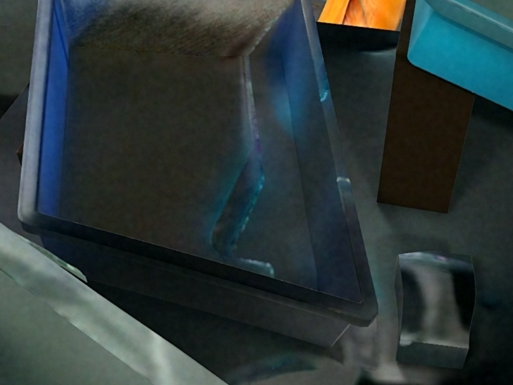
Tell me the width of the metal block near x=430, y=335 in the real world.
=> 51 mm
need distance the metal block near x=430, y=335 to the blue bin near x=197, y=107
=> 261 mm
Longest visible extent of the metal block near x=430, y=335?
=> 77 mm
